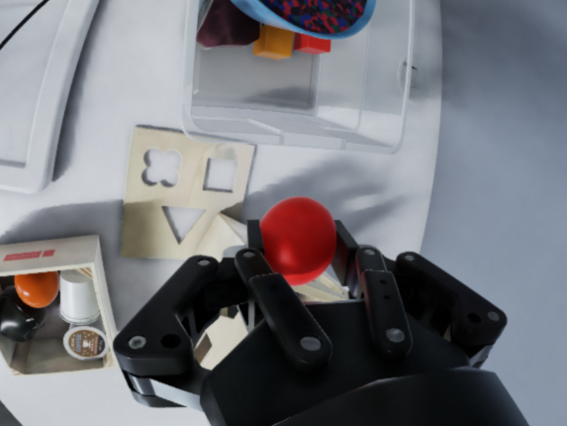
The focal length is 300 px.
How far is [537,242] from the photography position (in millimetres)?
335

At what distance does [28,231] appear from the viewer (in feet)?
0.735

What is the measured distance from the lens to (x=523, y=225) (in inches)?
13.96

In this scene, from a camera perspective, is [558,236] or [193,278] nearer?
[193,278]

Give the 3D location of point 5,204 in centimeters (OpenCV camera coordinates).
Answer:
(-26.5, -1.3, 20.4)

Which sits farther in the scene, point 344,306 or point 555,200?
point 555,200

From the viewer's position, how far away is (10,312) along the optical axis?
190 mm

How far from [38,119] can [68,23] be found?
0.088 m

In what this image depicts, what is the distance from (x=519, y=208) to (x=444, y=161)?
0.510ft

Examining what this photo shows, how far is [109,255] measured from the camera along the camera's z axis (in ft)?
0.908

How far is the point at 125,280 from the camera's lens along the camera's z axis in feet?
0.964

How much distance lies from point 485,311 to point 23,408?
0.545 m

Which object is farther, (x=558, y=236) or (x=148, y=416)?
(x=148, y=416)

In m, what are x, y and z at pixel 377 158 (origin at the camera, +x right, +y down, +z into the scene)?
(0.133, -0.078, 0.413)

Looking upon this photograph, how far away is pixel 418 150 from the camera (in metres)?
0.453

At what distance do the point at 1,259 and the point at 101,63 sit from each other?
20.2 cm

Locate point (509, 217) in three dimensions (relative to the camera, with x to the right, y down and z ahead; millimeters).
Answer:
(345, 1, 377)

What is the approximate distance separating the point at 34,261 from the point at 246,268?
0.218m

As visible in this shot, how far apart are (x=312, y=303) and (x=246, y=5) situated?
224 millimetres

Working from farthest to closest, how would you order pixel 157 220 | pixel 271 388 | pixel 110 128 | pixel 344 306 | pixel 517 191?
pixel 517 191 > pixel 157 220 > pixel 110 128 > pixel 344 306 > pixel 271 388

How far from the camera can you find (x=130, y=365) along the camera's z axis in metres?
0.069

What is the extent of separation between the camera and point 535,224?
1.103 ft

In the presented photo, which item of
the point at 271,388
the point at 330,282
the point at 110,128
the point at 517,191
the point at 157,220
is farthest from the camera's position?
the point at 517,191
